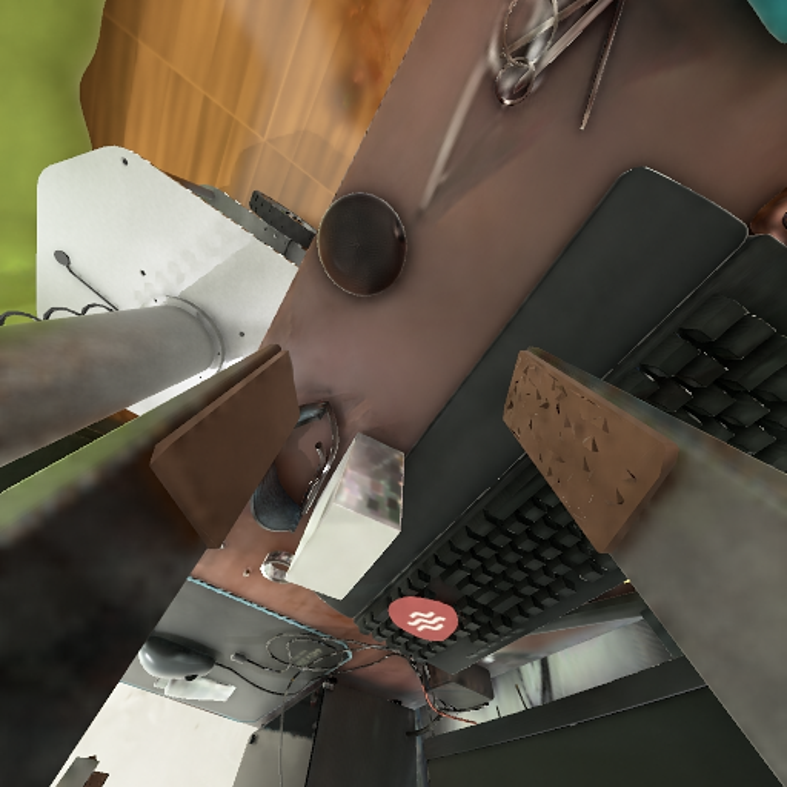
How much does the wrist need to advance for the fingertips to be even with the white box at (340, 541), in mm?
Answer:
27
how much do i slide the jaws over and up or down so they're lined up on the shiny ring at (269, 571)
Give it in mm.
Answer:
left: 153, down: 295
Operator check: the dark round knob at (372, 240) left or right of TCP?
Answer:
left
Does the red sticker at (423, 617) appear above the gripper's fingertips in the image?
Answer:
no
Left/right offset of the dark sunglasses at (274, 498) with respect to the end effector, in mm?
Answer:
left: 116
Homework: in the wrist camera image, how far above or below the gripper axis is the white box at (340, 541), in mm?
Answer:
down: 124
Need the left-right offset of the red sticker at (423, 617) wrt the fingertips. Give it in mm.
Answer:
right: 29
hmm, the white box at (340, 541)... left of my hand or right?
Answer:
left
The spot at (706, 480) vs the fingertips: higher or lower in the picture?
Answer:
lower
